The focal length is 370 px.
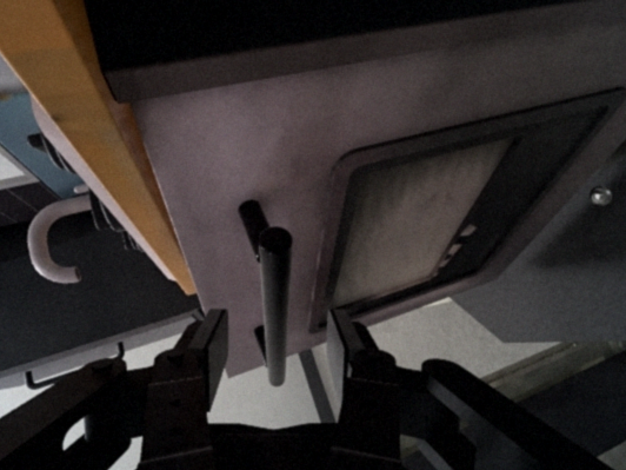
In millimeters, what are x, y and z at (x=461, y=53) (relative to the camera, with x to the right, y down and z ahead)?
(66, -81, 168)

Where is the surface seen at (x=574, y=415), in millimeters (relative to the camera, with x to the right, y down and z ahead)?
(210, 145, 309)

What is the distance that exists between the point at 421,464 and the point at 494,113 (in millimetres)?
276

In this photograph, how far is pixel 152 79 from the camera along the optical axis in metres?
0.116

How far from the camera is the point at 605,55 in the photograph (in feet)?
0.694

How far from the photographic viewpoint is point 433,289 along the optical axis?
39.8cm

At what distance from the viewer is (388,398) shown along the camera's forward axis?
83 millimetres

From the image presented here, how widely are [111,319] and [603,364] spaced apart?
2.510 feet

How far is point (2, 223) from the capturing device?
2.315ft

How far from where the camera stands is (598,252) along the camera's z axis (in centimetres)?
40.0

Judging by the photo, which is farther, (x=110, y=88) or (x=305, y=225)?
(x=305, y=225)

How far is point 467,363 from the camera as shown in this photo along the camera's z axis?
0.941 metres

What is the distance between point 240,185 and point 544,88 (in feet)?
0.578

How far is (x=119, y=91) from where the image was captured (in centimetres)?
11.5

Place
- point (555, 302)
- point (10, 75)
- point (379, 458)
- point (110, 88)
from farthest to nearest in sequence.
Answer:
point (555, 302) → point (10, 75) → point (110, 88) → point (379, 458)

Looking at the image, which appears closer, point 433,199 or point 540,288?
point 433,199

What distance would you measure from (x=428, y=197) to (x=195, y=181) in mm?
169
